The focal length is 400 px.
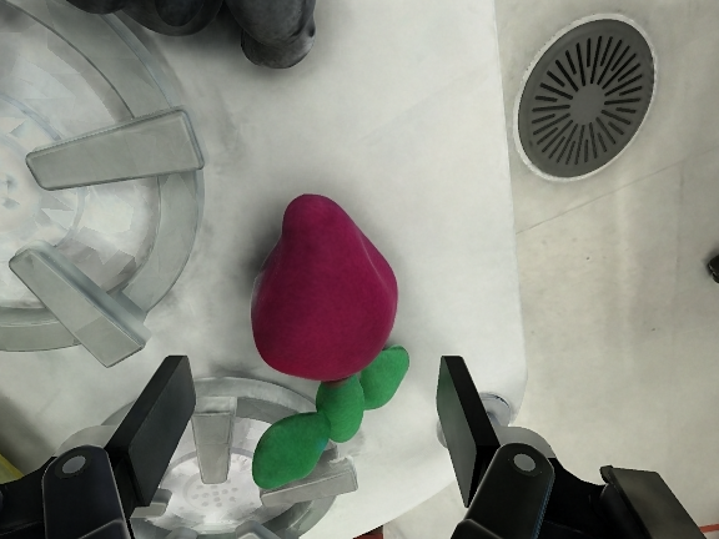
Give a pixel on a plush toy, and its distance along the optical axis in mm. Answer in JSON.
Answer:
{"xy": [300, 283], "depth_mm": 123}

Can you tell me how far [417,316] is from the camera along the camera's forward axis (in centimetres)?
19.0

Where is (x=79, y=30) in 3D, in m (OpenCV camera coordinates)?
(-0.078, -0.066, 0.106)

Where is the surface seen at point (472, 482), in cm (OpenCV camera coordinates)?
(2.7, 5.1, 9.7)

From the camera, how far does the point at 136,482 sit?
93mm

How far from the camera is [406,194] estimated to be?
16.1 centimetres

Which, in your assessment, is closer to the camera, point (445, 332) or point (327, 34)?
point (327, 34)

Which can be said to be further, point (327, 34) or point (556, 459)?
point (327, 34)

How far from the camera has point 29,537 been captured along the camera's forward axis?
7.6 centimetres

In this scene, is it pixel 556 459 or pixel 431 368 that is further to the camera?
pixel 431 368

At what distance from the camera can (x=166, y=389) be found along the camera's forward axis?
0.356ft

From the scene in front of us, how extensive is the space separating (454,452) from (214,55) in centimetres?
14.1

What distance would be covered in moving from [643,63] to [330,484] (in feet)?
2.47

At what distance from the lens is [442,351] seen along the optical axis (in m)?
0.20

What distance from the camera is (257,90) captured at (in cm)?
13.3

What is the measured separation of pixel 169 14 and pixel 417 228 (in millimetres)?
114

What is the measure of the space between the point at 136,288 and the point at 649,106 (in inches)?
31.74

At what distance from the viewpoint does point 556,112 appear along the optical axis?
2.066ft
